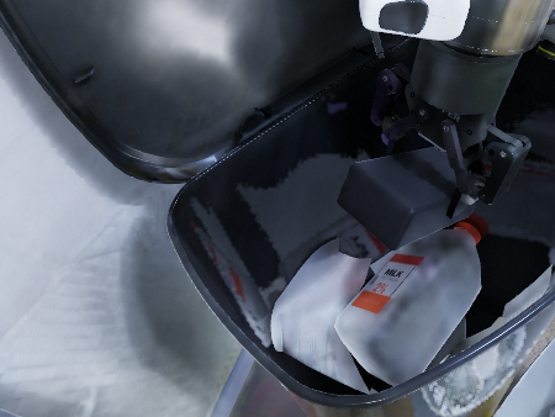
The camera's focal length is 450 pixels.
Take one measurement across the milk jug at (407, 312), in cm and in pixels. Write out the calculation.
True size ≈ 23.2 cm
Edge pixels: (361, 365), (473, 239)
Size in the image = √((473 - 361)² + (365 - 239)²) = 169 px
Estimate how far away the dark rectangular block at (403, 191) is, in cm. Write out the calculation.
True size ≈ 8.3 cm
Edge pixels: (387, 155), (424, 236)
Size in the image = √((424 - 387)² + (236 - 155)²) = 89 px
Distance = focal length · true size / size in the image = 450 · 8.3 / 89 = 42.0 cm
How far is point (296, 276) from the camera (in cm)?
52.5
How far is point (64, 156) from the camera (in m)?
0.393
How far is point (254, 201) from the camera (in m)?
0.429
